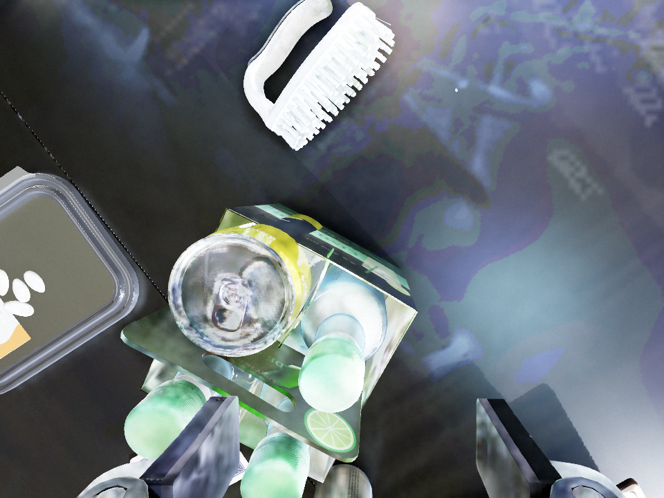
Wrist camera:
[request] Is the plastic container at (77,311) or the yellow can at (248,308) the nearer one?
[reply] the yellow can
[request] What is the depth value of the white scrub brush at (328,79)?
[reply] 25.8 cm
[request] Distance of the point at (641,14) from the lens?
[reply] 26.5 cm
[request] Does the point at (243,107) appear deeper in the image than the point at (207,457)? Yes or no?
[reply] yes
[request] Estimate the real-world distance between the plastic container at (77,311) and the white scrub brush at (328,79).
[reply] 27.1 cm
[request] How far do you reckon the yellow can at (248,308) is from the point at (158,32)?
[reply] 24.6 cm
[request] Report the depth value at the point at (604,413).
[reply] 30.8 cm
